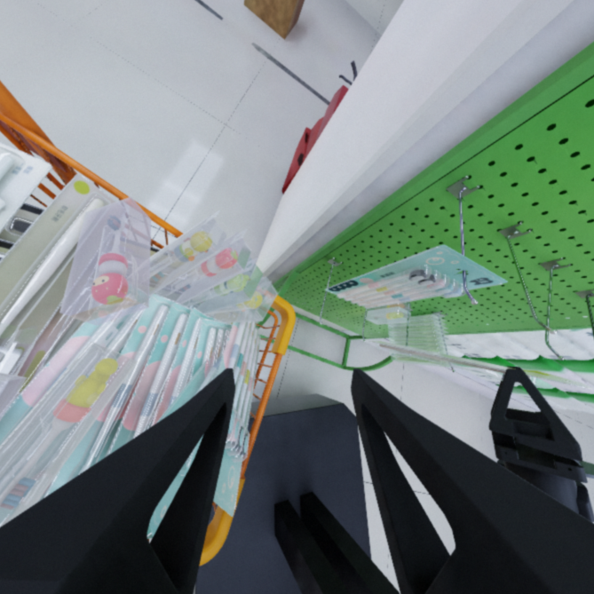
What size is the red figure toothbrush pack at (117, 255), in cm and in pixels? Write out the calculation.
Actual size ≈ 13.0 cm
Edges: (100, 323), (133, 198)
Apparent size = √((133 - 100)² + (323 - 198)²) = 129 px
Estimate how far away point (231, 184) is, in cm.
120.5
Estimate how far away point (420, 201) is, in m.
0.345
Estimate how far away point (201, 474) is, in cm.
7.7
